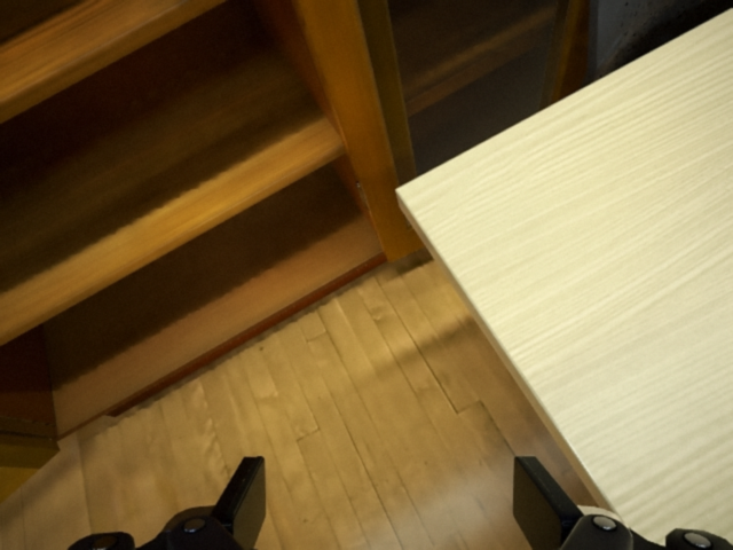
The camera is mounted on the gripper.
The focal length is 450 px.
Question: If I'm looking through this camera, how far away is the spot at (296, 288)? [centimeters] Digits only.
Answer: 105.3

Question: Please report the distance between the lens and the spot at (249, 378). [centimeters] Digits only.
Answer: 111.7

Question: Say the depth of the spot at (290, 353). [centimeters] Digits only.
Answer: 112.3

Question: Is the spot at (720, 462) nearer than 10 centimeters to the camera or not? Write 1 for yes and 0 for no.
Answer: 0

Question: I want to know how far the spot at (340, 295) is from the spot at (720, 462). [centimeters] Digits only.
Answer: 94.5

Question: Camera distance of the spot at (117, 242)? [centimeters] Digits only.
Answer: 78.4

